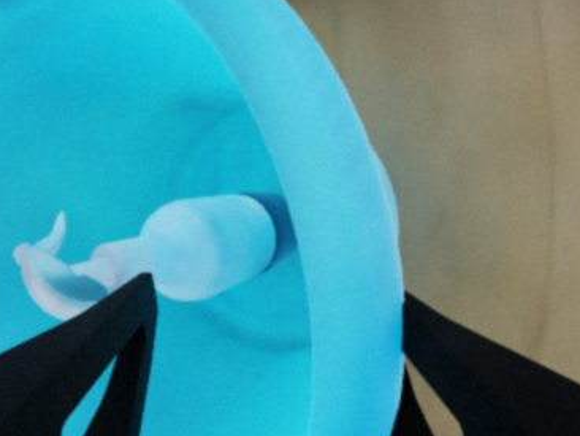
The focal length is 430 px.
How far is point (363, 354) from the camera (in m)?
0.08
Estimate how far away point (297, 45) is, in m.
0.08
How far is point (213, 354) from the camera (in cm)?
38.3
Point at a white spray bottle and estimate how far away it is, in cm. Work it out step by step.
Pixel: (257, 229)
Opposite edges: (200, 198), (237, 283)
Span in the image = √((237 − 200)² + (283 − 198)²) = 93 px
Actual span ≈ 6.5 cm
Depth = focal length × actual span ÷ span in the image = 430 × 6.5 ÷ 93 = 30.1 cm
